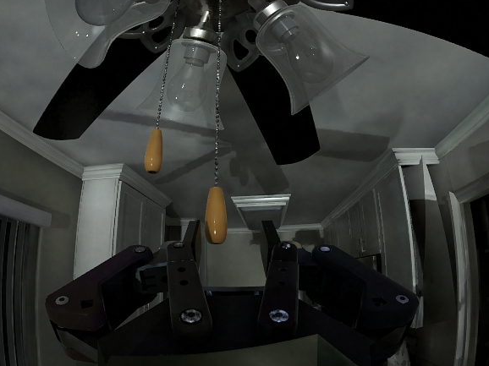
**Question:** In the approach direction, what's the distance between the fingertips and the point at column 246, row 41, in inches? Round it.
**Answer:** 12 inches

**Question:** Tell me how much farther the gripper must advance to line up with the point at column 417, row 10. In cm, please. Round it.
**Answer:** 19 centimeters

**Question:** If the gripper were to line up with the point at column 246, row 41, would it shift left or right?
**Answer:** right

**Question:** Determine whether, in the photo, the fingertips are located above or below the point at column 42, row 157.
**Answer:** below

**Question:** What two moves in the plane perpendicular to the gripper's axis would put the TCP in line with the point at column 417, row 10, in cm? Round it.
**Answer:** 30 centimeters right / 27 centimeters up

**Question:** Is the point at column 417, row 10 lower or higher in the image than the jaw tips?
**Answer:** higher

